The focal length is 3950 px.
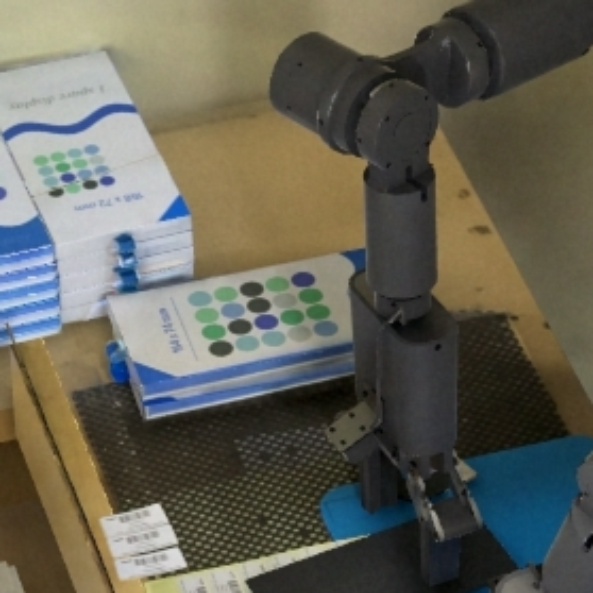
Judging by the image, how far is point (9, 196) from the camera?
288.7cm

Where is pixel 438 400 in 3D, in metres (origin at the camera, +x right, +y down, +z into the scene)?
(0.093, 0.068, 2.589)

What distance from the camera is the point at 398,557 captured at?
2701mm

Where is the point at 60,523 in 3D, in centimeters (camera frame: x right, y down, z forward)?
(-16.3, 15.7, 273.0)

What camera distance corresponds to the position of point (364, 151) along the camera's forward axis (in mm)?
2508

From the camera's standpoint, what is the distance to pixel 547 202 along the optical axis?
3.251 metres

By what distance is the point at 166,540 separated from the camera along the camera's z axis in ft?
8.646

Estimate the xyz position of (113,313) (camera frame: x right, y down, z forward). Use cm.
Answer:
(-13.2, 1.2, 285.9)

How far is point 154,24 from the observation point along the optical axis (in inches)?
119.09

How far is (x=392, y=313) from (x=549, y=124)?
650mm

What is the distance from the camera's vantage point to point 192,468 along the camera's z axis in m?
2.780

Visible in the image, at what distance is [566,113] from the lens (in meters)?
3.195

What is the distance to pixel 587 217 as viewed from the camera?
3274 mm
